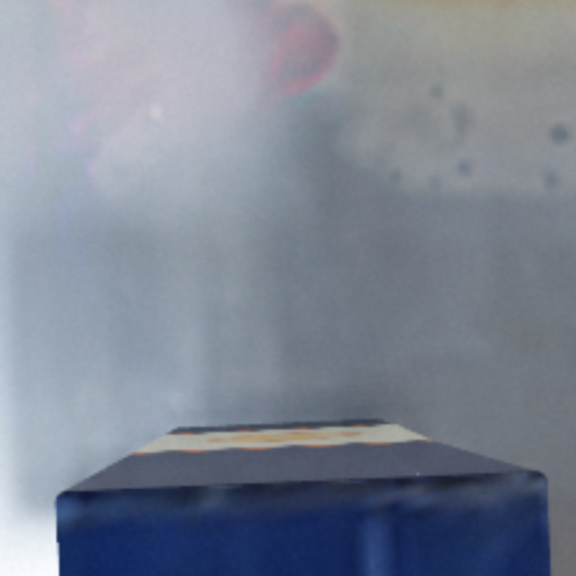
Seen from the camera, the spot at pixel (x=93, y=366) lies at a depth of 0.273 metres.
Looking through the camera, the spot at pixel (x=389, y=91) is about 0.279 metres away.
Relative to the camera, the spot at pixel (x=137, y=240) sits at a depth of 0.275 metres.
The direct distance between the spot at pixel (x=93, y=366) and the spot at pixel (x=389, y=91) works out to 0.085 metres.
